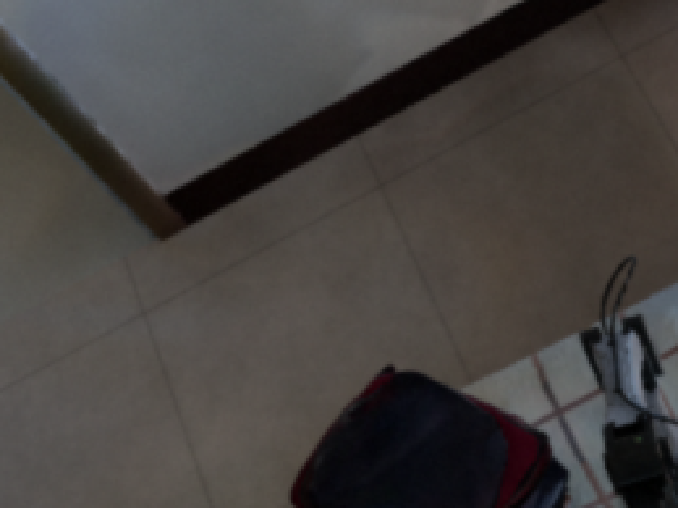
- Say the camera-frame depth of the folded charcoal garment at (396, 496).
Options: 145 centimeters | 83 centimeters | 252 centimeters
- 252 centimeters
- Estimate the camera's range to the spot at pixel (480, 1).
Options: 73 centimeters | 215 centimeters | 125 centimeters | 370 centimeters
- 370 centimeters
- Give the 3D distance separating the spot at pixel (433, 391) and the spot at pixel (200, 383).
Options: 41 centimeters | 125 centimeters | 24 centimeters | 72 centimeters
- 125 centimeters
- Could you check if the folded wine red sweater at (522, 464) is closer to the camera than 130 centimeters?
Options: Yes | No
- No
